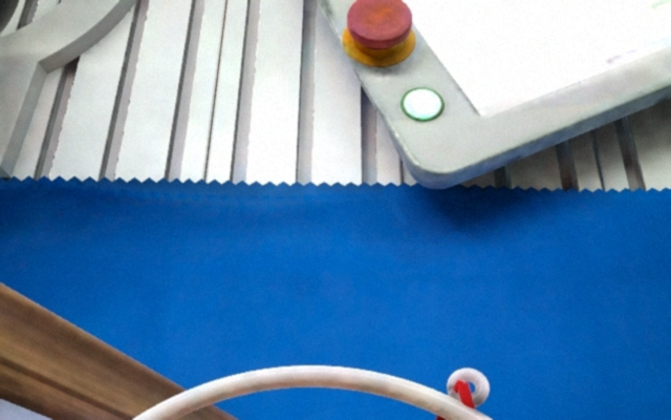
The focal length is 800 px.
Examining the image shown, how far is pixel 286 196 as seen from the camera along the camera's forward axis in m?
0.469

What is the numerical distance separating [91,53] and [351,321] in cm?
26.7

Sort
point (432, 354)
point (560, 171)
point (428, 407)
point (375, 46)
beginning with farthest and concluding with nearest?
point (560, 171) > point (375, 46) > point (432, 354) > point (428, 407)

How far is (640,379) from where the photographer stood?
1.335ft

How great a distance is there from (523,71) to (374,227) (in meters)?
0.129

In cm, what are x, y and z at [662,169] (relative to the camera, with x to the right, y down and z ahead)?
(19.8, -2.4, 48.2)

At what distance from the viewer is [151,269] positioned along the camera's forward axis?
446 mm

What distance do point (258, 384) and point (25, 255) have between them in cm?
29.8

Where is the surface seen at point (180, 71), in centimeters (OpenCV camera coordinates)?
(-10.3, -9.2, 53.1)

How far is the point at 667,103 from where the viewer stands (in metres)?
0.511

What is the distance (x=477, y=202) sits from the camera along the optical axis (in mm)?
469

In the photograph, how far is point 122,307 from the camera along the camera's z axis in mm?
433

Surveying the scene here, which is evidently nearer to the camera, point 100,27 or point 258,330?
point 258,330

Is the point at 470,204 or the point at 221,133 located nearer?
the point at 470,204

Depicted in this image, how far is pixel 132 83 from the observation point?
0.538 metres

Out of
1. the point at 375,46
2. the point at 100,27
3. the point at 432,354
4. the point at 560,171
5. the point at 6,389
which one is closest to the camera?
the point at 6,389

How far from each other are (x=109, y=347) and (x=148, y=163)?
9.10 inches

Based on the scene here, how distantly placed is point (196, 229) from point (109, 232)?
0.159 feet

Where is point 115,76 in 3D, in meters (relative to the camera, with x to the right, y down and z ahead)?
(-0.146, -0.089, 0.530)

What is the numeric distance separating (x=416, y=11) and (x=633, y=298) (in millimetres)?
217

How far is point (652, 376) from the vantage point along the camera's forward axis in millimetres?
408

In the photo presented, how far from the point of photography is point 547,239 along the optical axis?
45.4 cm

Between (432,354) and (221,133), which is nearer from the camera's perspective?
(432,354)
